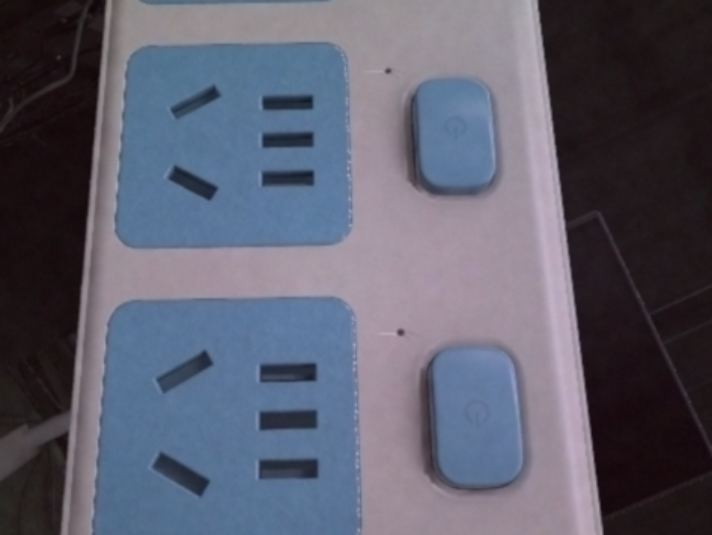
depth at the spot at column 53, row 445	1.748 m.
est. distance the spot at column 256, row 115 to the spot at column 53, row 445	1.782 m.
the spot at column 209, row 351 z distance from camera	0.113 m.
the spot at column 256, row 115 observed depth	0.126 m.
depth of the spot at column 249, row 368	0.113 m.
distance from camera to the spot at column 191, row 291	0.116 m.
distance between the spot at column 392, row 380 and the spot at column 249, row 368	0.019 m.
